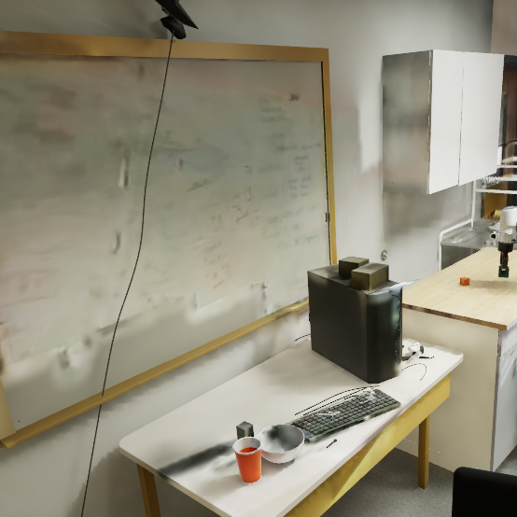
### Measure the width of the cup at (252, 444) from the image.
0.08 m

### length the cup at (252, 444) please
0.14 m

